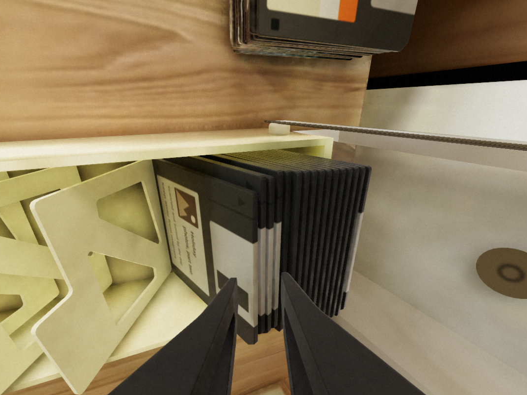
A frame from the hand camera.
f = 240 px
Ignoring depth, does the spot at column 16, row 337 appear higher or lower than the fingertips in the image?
lower
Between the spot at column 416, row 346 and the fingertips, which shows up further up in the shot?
the fingertips
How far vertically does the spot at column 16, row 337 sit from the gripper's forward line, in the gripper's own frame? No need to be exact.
5cm down
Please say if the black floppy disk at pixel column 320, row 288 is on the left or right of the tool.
right
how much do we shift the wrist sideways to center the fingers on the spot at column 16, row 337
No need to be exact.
15cm left
